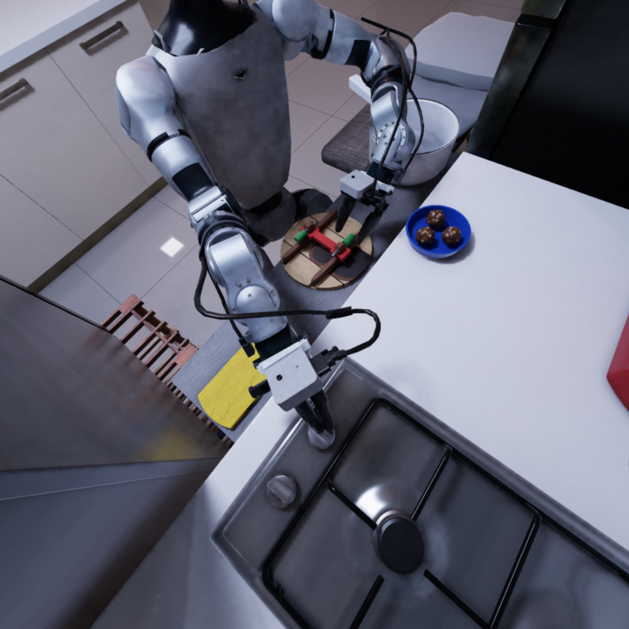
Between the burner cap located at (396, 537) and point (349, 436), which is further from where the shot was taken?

point (349, 436)

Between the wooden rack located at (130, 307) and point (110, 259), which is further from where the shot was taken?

point (110, 259)

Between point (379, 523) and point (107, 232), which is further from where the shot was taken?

point (107, 232)

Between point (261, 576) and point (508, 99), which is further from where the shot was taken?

point (508, 99)

